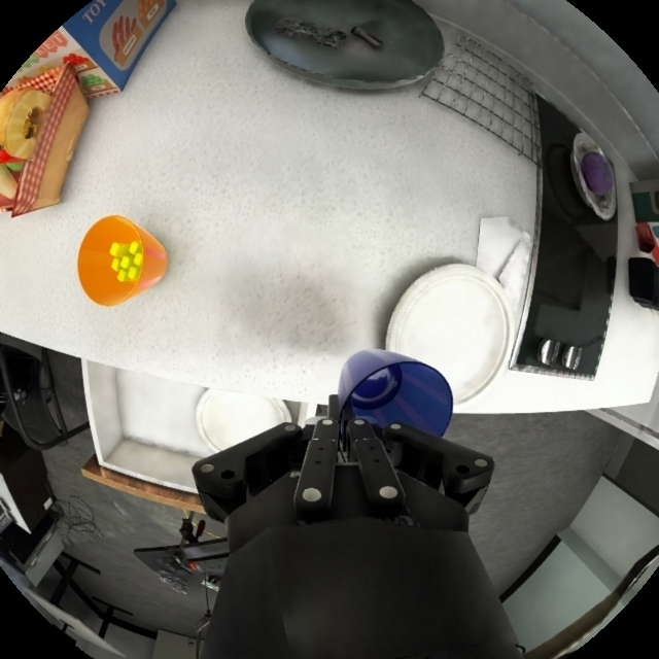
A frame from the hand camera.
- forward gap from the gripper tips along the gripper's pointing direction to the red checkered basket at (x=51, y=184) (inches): 1.7
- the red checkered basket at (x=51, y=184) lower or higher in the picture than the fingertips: higher
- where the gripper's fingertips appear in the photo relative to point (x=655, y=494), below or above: above
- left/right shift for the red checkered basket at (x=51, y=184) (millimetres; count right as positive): -347
